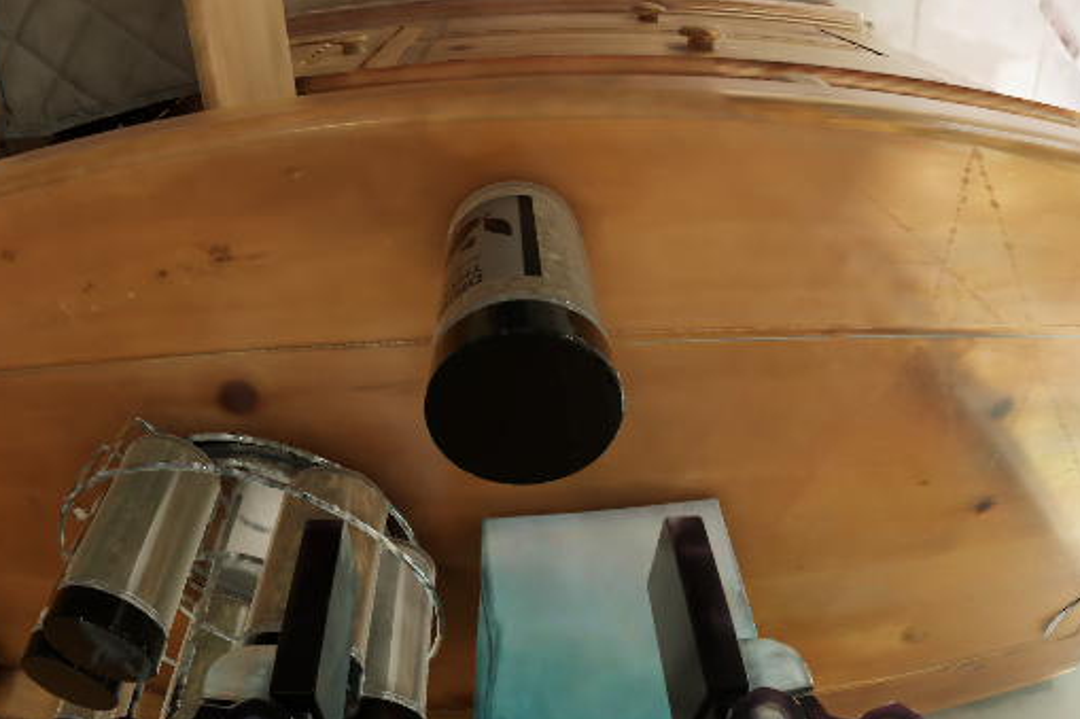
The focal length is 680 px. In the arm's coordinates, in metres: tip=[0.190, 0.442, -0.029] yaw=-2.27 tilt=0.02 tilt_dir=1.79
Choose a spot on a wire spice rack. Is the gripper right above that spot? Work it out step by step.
Wire spice rack: pixel (255, 467)
Spot straight below the gripper: (503, 438)
Offset right in the picture ≈ -0.097 m
Offset up in the picture ≈ -0.084 m
Picture right, in the arm's axes = (cos(yaw), sin(yaw)) = (cos(-2.27), sin(-2.27)) = (-0.644, -0.765)
Picture up, in the arm's axes = (-sin(yaw), cos(yaw)) = (0.765, -0.644)
Move = offset right × picture right + offset up × picture up = -0.097 × (-0.644, -0.765) + (-0.084) × (0.765, -0.644) = (-0.002, 0.128) m
Target = tip + move = (0.190, 0.442) + (-0.002, 0.128) = (0.188, 0.570) m
Length of the move = √((-0.002)² + 0.128²) = 0.128 m
Lined up (within 0.02 m)? 0.128 ≥ 0.02, so no
